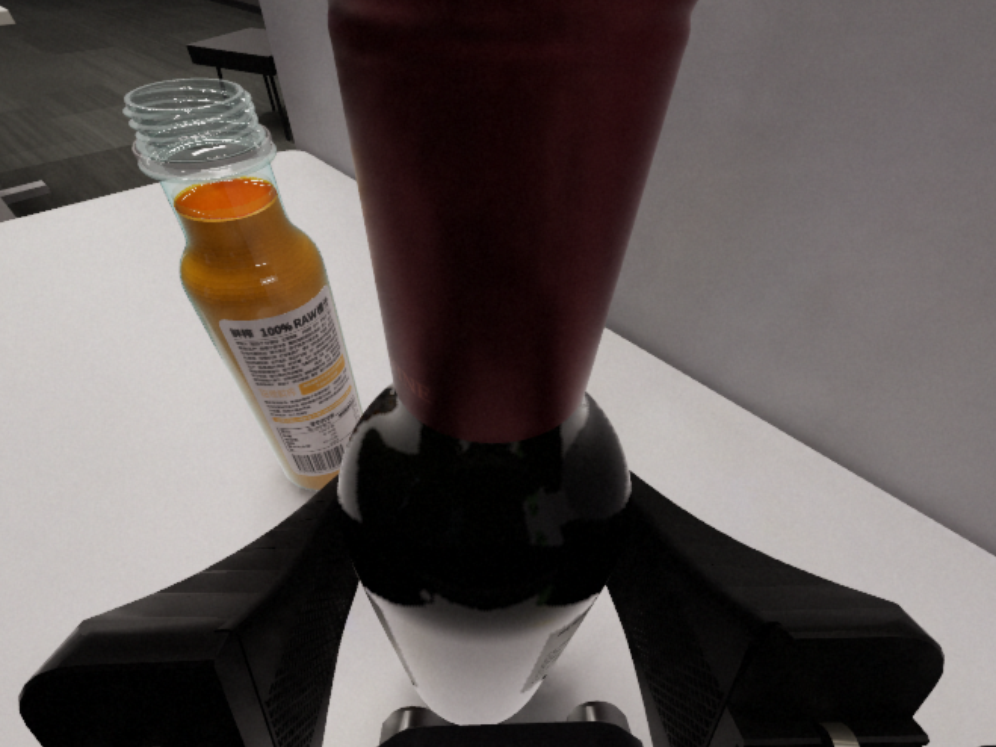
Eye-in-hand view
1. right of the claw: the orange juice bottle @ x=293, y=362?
Nope.
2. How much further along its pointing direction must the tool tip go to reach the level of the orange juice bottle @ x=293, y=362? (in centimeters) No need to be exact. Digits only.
8
